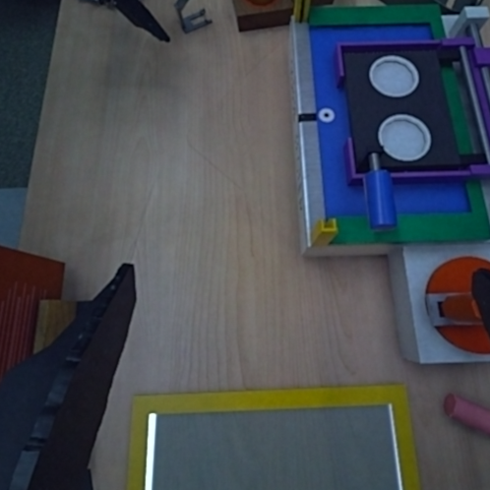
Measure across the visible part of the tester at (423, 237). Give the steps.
True size ~ 36.7 cm
Edge pixels: (390, 5), (442, 363)
Apparent size = sqrt((442 - 390)**2 + (363 - 5)**2) = 362 px
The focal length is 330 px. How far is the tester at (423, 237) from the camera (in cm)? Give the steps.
Distance = focal length * true size / apparent size = 330 * 36.7 / 362 = 33.5 cm
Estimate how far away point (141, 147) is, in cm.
39.2
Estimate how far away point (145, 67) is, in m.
0.424
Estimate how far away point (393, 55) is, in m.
0.334
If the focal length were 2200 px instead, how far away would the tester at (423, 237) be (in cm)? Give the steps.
Distance = focal length * true size / apparent size = 2200 * 36.7 / 362 = 223.0 cm
